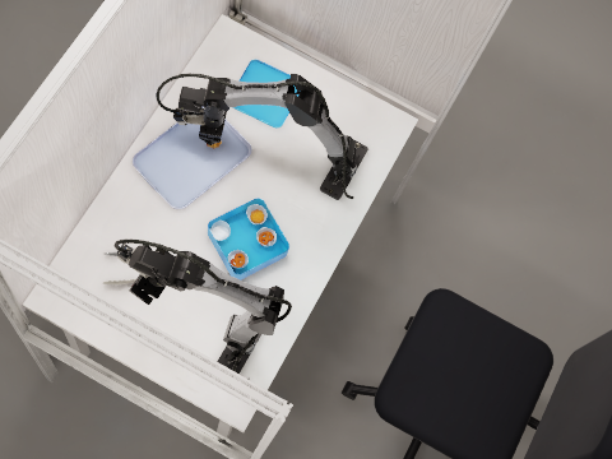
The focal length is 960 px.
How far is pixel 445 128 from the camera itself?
12.592ft

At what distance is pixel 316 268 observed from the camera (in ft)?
9.134

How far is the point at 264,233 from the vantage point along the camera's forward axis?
2.785 meters

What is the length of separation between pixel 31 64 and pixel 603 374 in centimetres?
241.5

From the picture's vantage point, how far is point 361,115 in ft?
9.757

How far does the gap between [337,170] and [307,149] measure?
0.396 ft

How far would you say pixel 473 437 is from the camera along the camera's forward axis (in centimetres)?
291.0

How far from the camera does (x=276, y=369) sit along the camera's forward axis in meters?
2.668

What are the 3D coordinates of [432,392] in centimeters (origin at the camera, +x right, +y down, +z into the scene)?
(38.9, 49.8, 294.3)

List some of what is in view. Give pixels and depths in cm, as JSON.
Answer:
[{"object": "blue box", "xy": [256, 262], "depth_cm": 276.5}, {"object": "purple tray", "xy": [186, 168], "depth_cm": 283.7}]

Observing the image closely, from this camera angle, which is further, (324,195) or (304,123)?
(324,195)

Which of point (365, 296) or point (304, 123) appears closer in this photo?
point (304, 123)

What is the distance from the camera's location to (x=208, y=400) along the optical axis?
261.4 centimetres

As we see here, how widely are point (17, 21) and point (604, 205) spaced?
2.433 metres

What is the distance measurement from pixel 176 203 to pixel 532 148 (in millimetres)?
1684

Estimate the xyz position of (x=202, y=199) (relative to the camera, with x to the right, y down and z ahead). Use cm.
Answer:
(-30.5, -8.8, 281.3)

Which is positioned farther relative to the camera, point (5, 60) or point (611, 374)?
point (5, 60)

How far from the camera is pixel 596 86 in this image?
13.103 ft
